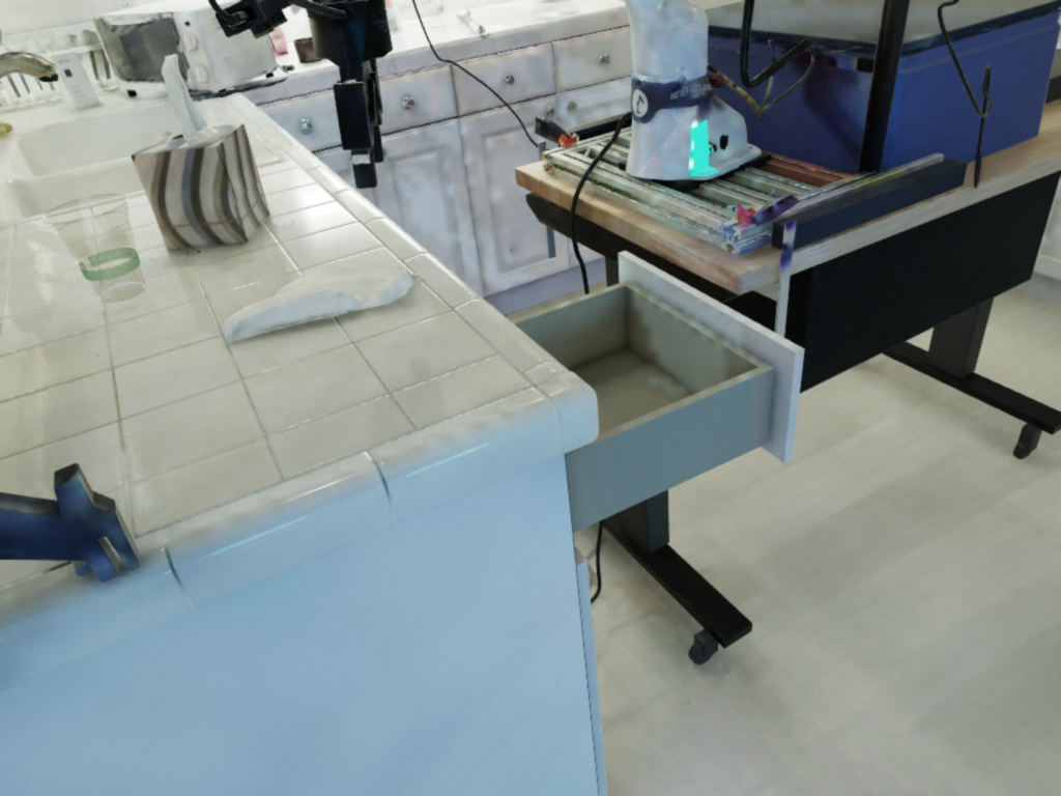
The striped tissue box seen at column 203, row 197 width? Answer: Approx. 148 mm
